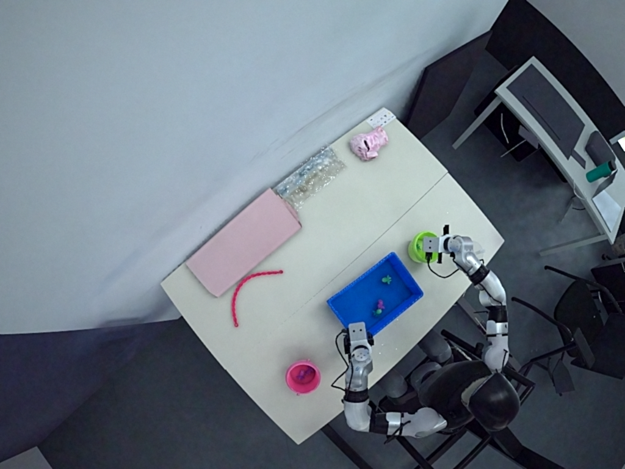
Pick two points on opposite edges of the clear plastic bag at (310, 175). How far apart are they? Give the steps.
Actual span ≈ 12.9 cm
Opposite edges: (300, 163), (322, 188)
Apparent span = √((322 - 300)² + (188 - 163)²) = 33 px
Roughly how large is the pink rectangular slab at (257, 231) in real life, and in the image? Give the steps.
Actual span ≈ 42.7 cm
Opposite edges: (200, 280), (289, 204)
Apparent span = √((289 - 200)² + (280 - 204)²) = 117 px
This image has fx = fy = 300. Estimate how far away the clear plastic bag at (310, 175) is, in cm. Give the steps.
Distance = focal length · actual span / apparent span = 300 · 12.9 / 33 = 117.3 cm
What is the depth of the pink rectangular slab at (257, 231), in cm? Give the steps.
Distance = focal length · actual span / apparent span = 300 · 42.7 / 117 = 109.5 cm
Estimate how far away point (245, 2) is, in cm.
37.1
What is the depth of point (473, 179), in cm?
203.6
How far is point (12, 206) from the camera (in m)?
0.312
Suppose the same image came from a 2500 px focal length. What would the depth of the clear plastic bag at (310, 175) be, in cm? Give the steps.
Distance = focal length · actual span / apparent span = 2500 · 12.9 / 33 = 977.3 cm
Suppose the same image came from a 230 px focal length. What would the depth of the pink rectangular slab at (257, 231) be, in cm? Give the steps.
Distance = focal length · actual span / apparent span = 230 · 42.7 / 117 = 83.9 cm
